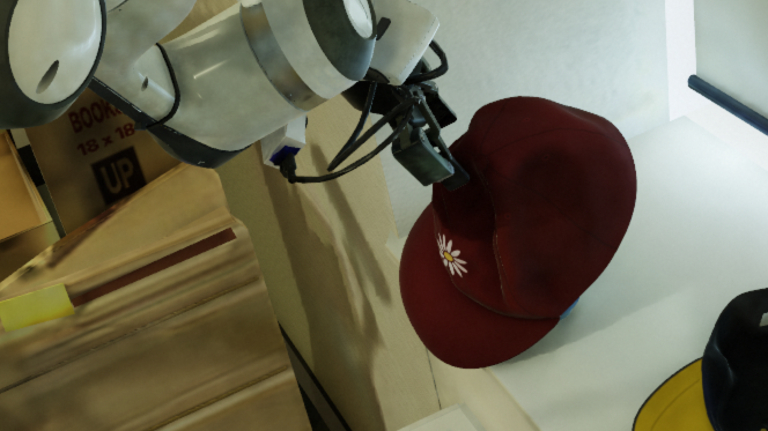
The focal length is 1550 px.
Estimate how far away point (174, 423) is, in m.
1.91
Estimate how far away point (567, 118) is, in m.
1.37
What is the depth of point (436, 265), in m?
1.48
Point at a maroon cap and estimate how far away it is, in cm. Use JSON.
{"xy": [552, 193], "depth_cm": 136.3}
